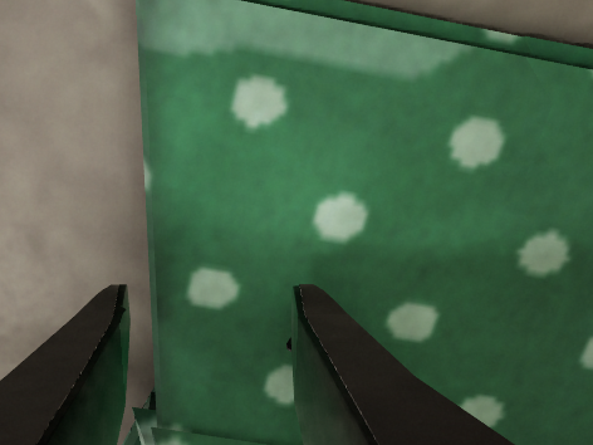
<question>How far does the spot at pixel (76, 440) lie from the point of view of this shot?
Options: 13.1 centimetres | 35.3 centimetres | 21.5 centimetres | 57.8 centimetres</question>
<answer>13.1 centimetres</answer>
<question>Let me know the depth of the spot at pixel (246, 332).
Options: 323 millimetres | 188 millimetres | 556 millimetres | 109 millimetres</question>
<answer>188 millimetres</answer>
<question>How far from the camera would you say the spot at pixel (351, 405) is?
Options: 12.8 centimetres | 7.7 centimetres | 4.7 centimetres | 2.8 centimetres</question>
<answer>12.8 centimetres</answer>
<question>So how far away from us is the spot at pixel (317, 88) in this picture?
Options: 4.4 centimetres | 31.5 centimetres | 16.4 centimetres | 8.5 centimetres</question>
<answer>16.4 centimetres</answer>
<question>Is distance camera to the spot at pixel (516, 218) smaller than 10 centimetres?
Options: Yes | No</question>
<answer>No</answer>
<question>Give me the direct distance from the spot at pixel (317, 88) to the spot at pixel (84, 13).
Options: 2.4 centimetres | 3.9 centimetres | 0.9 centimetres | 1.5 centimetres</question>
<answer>3.9 centimetres</answer>
